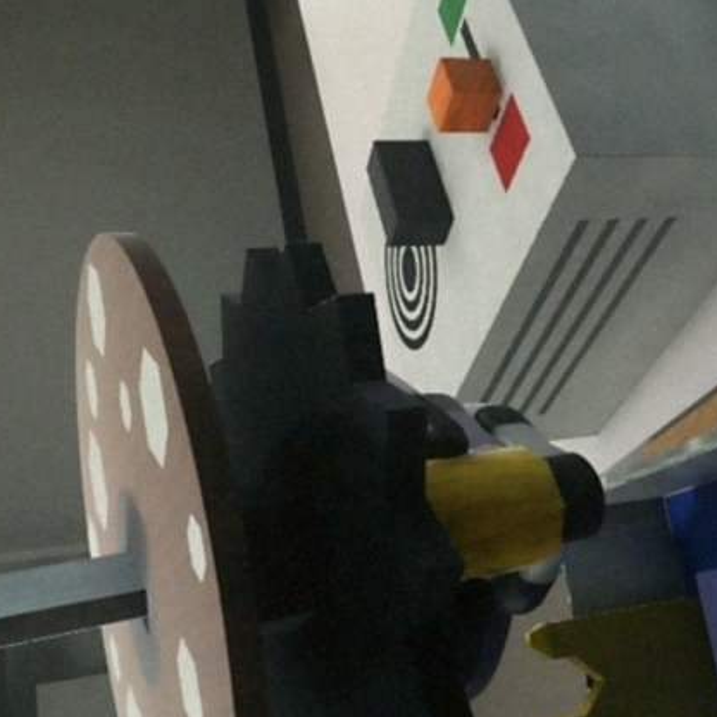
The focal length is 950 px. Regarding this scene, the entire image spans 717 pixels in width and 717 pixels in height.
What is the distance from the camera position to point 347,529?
138mm

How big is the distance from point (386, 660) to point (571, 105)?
7.36 inches

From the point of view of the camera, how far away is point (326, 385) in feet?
0.460

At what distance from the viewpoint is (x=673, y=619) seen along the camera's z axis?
12.92 inches

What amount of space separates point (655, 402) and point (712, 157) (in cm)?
12.9

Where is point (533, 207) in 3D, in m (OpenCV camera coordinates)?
(0.052, -0.045, 0.283)

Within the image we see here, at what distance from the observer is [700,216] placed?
0.292 m

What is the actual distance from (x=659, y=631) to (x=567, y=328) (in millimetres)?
112

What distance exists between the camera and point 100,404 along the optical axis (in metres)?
0.168

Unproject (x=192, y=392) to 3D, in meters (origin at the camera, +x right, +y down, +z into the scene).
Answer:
(-0.019, 0.004, 0.112)

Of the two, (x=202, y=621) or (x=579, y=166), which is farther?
(x=579, y=166)

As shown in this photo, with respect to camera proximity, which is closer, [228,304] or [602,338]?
[228,304]

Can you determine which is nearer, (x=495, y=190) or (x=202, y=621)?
(x=202, y=621)

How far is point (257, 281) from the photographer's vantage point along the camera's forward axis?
16.5 cm

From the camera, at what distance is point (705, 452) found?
253mm

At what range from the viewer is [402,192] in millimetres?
347

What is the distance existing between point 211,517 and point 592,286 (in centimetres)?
23.2
